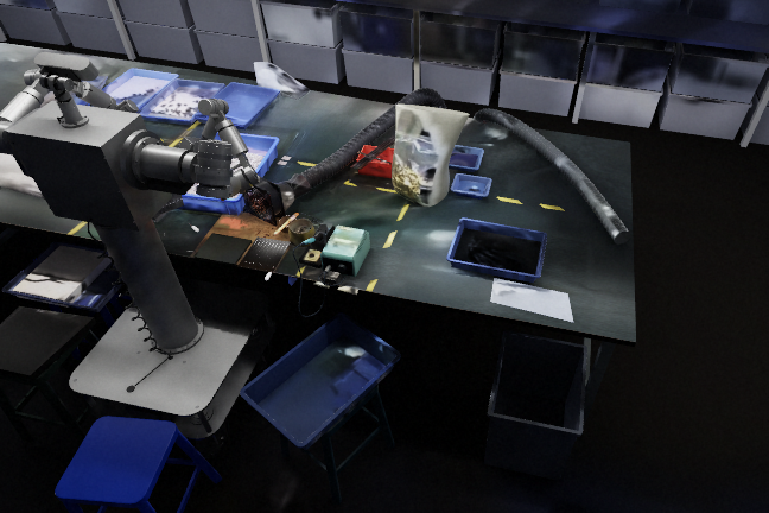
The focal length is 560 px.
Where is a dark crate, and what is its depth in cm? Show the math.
Pixel: (541, 438)
Edge pixels: (525, 472), (551, 338)
Span in the image = sqrt((551 - 525)^2 + (472 - 338)^2) = 136 px
Real span: about 54.2 cm
Depth = focal length * real span / span in the image = 560 * 54.2 / 136 = 223.2 cm
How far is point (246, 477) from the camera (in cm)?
221.5
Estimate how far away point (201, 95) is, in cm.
283.5
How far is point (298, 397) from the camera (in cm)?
196.8
